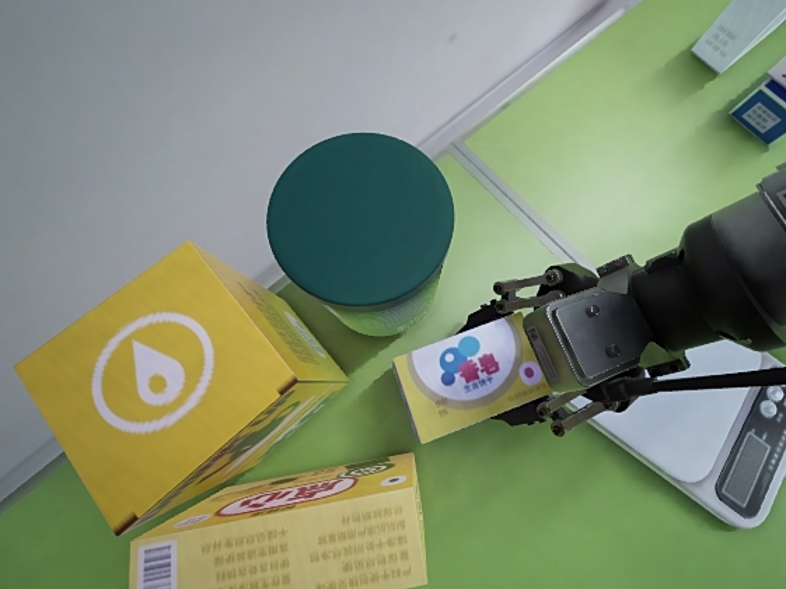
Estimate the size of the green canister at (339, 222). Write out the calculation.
Actual size ≈ 10.2 cm
Edge pixels: (266, 222), (453, 222)
Size in the image = 453 − 266 = 187 px
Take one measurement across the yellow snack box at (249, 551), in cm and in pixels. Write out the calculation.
Actual size ≈ 15.3 cm
Edge pixels: (129, 577), (422, 515)
Size in the image = √((422 − 129)² + (577 − 515)²) = 299 px
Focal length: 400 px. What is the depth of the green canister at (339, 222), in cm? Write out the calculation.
Depth = focal length × actual size ÷ size in the image = 400 × 10.2 ÷ 187 = 21.8 cm
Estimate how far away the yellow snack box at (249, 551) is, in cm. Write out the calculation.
Depth = focal length × actual size ÷ size in the image = 400 × 15.3 ÷ 299 = 20.5 cm
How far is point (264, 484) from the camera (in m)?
0.30
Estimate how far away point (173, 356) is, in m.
0.19
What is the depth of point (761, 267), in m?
0.17
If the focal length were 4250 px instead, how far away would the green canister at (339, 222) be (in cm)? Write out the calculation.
Depth = focal length × actual size ÷ size in the image = 4250 × 10.2 ÷ 187 = 231.8 cm
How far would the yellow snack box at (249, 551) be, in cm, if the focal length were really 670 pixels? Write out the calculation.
Depth = focal length × actual size ÷ size in the image = 670 × 15.3 ÷ 299 = 34.3 cm
